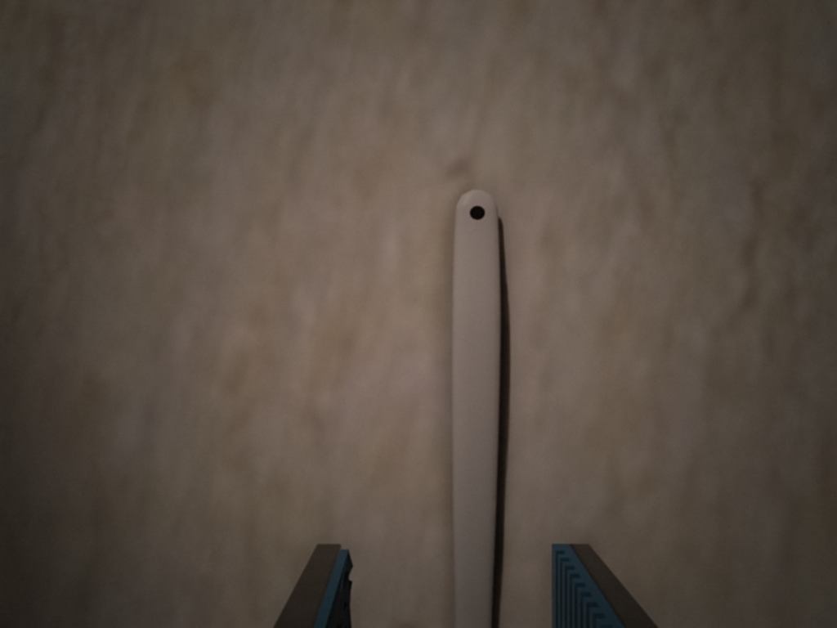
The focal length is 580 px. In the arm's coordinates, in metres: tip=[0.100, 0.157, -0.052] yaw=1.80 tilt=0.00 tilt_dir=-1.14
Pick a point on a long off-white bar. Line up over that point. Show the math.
Long off-white bar: at (481, 410)
Going straight down, the gripper lands at: (447, 541)
Offset right in the picture ~ 0.009 m
Offset up in the picture ~ 0.040 m
Picture right, in the arm's axes = (cos(yaw), sin(yaw)) = (cos(1.80), sin(1.80)) = (-0.227, 0.974)
Picture up, in the arm's axes = (-sin(yaw), cos(yaw)) = (-0.974, -0.227)
Move = offset right * picture right + offset up * picture up = 0.009 * (-0.227, 0.974) + 0.040 * (-0.974, -0.227) = (-0.041, 0.000) m
Goal = tip + move = (0.100, 0.157) + (-0.041, 0.000) = (0.059, 0.157) m
Length of the move = sqrt((-0.041)**2 + 0.000**2) = 0.041 m
Lined up before the move (within 0.02 m)? 0.041 >= 0.02, so no
